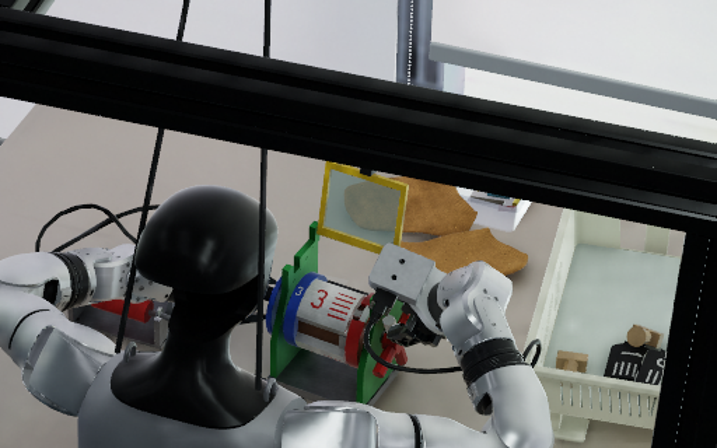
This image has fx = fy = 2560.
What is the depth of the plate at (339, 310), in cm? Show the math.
Real size ≈ 6.8 cm
Edge pixels: (302, 298), (359, 317)
Size in the image = √((359 - 302)² + (317 - 298)²) = 60 px
Distance = focal length · real size / size in the image = 2560 · 6.8 / 60 = 290.1 cm
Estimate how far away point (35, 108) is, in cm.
329.3
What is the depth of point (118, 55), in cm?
151.7
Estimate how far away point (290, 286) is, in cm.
281.0
